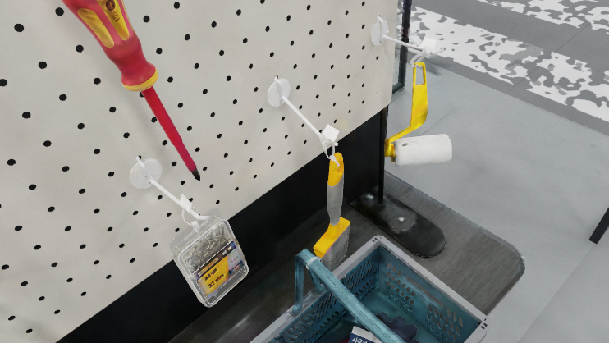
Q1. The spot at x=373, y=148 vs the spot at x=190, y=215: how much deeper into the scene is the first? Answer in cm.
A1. 32.4 centimeters

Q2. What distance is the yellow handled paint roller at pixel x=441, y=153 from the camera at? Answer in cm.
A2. 63.0 centimeters

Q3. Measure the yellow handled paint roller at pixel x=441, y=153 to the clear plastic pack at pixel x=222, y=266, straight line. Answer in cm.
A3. 36.0 centimeters

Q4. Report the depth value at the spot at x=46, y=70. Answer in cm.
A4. 32.7 centimeters

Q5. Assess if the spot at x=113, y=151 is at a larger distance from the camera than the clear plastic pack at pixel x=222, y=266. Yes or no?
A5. No

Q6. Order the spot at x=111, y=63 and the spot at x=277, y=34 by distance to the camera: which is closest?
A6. The spot at x=111, y=63

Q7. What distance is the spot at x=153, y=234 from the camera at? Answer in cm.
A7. 47.8 centimeters

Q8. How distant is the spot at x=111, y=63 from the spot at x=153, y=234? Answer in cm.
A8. 19.9 centimeters

